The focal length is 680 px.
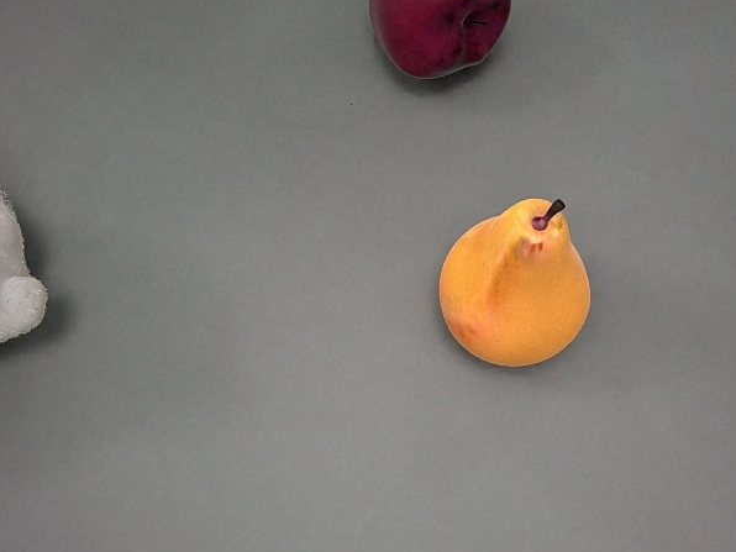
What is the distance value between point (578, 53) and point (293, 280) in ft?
0.728

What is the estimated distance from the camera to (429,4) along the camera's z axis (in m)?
0.355

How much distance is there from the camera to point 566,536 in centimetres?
31.5

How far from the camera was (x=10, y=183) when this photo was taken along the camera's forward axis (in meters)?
0.424

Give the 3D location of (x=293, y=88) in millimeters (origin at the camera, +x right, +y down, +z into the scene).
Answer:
(-47, -118, 428)

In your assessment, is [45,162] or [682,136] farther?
[45,162]

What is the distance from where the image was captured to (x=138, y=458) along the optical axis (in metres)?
0.351

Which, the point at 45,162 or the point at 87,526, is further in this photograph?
the point at 45,162

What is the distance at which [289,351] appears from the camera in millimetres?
363

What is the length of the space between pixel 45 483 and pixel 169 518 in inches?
2.77

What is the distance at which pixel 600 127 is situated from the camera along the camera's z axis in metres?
0.393

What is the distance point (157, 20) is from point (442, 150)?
0.220 m

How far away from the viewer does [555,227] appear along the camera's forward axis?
0.907 ft

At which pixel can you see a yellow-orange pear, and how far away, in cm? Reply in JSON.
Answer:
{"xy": [489, 277], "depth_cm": 29.4}

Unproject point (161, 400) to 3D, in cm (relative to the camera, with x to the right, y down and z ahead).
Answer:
(-10.9, 6.6, 36.1)

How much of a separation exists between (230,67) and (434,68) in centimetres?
14.1

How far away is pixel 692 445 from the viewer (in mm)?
323

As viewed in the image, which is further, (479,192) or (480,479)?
(479,192)
